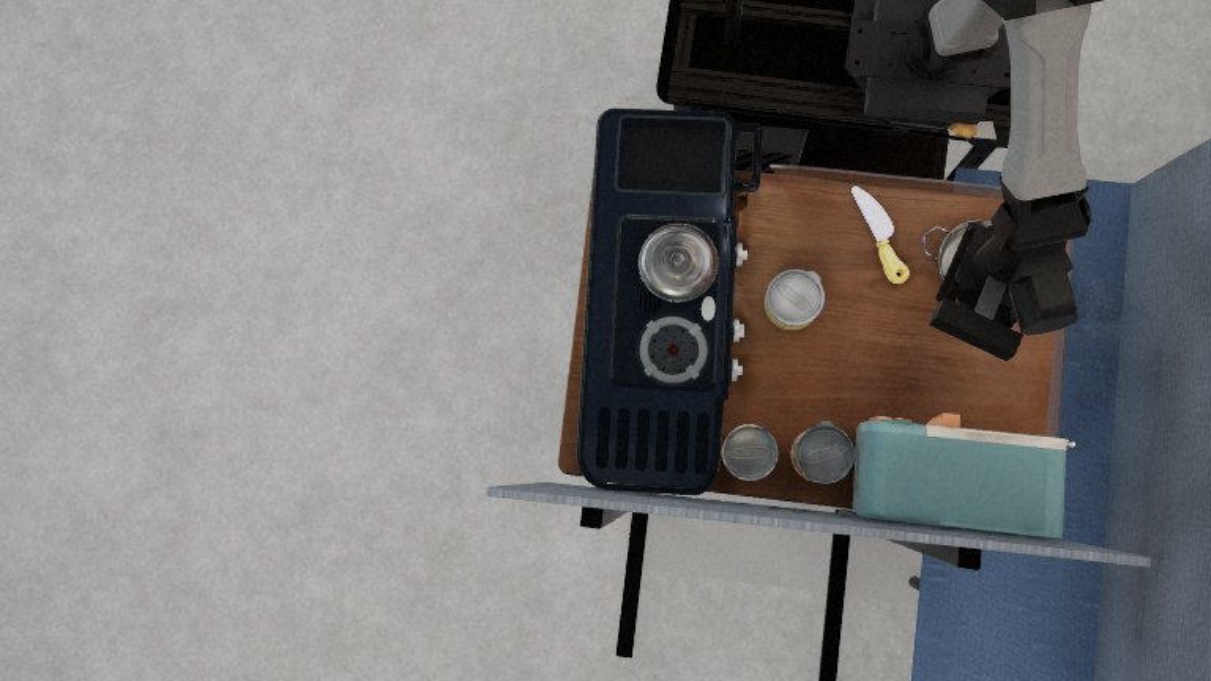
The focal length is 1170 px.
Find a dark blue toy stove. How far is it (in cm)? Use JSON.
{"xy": [633, 394], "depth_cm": 138.4}
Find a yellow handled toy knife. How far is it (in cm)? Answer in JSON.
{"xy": [883, 224], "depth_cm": 141.8}
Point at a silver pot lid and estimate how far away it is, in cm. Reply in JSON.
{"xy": [674, 276], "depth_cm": 137.2}
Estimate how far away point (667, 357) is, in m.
1.384
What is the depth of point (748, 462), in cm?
135.8
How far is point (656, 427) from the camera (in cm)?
137.8
